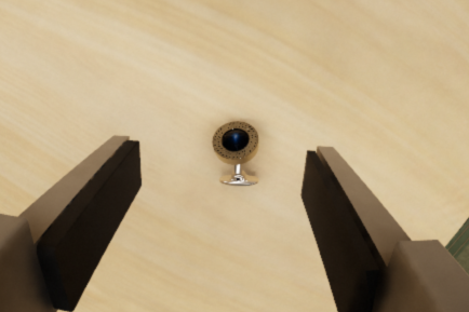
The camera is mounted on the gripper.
> What's the planar correction from the current tool axis to the spot at pixel (2,60)? Reply in plain English.
Along its own axes, the gripper should go toward the spot at pixel (2,60) by 10.3 centimeters left and 2.5 centimeters up.
> how much left or right till im lined up with the spot at pixel (179,31)
Reply in plain English.
The lateral offset of the spot at pixel (179,31) from the gripper fingertips is 1.9 centimeters left.
> What's the distance from my viewpoint to the spot at pixel (179,31)? Reply in plain English.
The distance between the camera and the spot at pixel (179,31) comes out to 12.9 centimeters.
> What is the up/down distance the TCP must travel in the tool frame to align with the spot at pixel (179,31)? Reply in plain English.
Measured in the wrist cam image, the spot at pixel (179,31)'s vertical distance from the end effector's aim line is 3.2 centimeters up.
> How far in front of the tool tip does the spot at pixel (2,60) sit along the approach axis, ignoring sideways offset? Reply in plain English.
The approach-axis offset between the TCP and the spot at pixel (2,60) is 5.8 centimeters.
